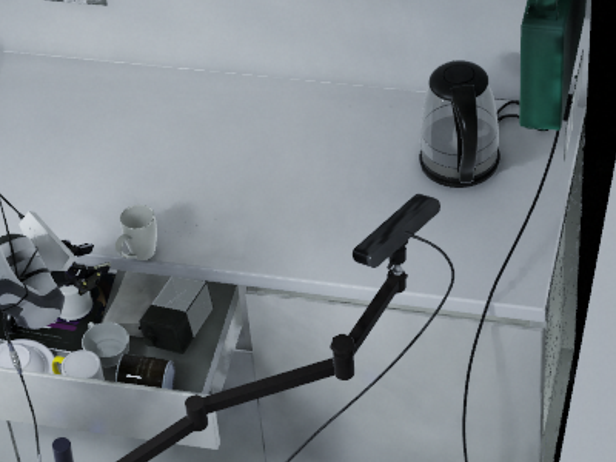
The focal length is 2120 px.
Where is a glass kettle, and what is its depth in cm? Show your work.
Location: (462, 110)
Endpoints: (459, 60), (459, 178)
Size in the image = 178 - 60 = 118 px
Physical size: about 24.1 cm
Depth = focal length * physical size / size in the image = 2120 * 24.1 / 118 = 433.0 cm
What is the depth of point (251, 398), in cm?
341.4
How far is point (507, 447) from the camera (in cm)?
440.7
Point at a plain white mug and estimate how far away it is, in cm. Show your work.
Location: (142, 247)
Endpoints: (133, 258), (141, 205)
Size in the image = sqrt((141 - 133)^2 + (258 - 205)^2) = 54 px
Physical size: about 10.9 cm
Depth = focal length * physical size / size in the image = 2120 * 10.9 / 54 = 427.9 cm
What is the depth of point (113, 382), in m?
4.155
